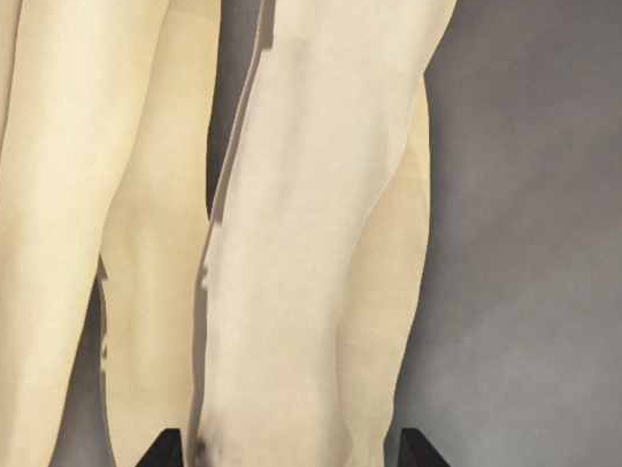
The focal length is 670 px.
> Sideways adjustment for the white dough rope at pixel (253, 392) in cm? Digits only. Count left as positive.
0.7
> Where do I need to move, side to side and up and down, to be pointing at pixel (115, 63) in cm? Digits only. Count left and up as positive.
3.7, 6.1
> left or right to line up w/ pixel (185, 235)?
left
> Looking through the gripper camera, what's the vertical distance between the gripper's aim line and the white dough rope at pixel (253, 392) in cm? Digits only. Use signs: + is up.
0.9
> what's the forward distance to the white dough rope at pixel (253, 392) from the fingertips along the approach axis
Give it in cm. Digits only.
0.6
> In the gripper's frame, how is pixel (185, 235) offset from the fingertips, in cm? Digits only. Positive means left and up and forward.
2.4, 2.1, 4.5
